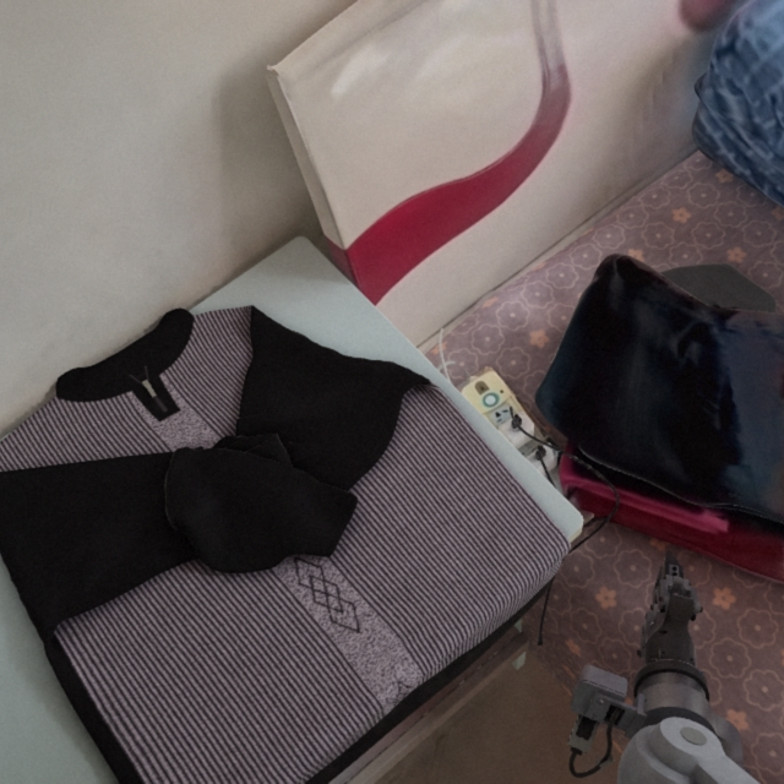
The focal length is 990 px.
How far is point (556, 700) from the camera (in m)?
1.601
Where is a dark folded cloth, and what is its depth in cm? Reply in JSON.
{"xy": [638, 379], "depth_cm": 119.7}
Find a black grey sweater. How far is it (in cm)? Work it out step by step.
Position in the image: (284, 636)
Endpoints: (62, 688), (433, 382)
Size in the image = sqrt((433 - 62)^2 + (688 - 382)^2) = 481 px
Physical size ≈ 49.0 cm
Depth = focal length * physical size / size in the image = 990 * 49.0 / 481 = 100.9 cm
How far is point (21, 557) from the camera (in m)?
1.030
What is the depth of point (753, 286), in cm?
131.2
